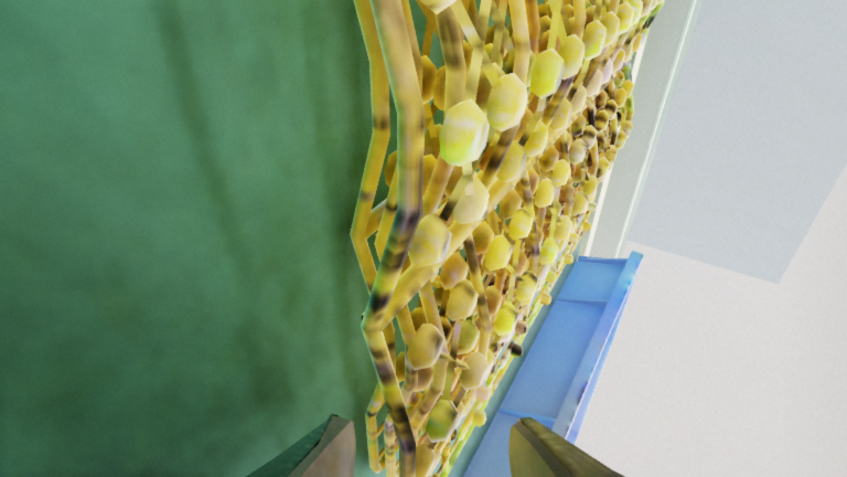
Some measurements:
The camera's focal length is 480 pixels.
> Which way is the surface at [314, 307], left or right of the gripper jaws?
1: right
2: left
2: left
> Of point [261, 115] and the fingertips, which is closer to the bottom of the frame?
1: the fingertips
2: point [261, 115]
1: the fingertips
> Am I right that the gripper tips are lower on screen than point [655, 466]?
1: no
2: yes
1: no
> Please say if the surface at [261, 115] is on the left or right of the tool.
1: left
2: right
1: left
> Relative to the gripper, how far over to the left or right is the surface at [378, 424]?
1.6 cm to the left
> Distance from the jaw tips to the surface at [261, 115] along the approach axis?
0.8 cm
